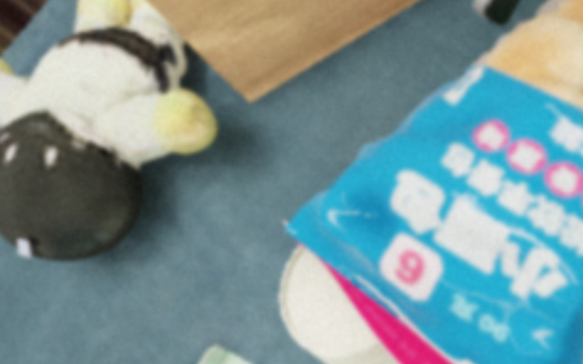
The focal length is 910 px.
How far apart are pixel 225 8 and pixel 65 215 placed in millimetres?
129

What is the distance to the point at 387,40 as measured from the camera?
0.474 meters

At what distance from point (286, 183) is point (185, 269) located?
70 millimetres

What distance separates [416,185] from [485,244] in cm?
2.9

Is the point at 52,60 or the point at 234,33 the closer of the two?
the point at 234,33

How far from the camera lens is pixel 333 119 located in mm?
471

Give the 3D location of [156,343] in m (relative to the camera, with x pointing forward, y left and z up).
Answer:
(0.472, 0.069, -0.082)

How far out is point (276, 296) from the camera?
1.471ft

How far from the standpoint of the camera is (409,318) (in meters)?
0.302

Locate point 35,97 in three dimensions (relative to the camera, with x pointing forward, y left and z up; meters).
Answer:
(0.501, 0.140, 0.047)

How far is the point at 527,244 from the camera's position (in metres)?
0.261

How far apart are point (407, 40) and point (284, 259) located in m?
0.129

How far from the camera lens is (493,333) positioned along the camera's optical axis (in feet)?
0.900

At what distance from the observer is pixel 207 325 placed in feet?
1.512

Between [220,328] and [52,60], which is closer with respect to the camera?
[220,328]

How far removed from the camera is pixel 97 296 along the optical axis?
50.1cm

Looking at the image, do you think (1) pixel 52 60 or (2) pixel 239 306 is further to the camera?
(1) pixel 52 60
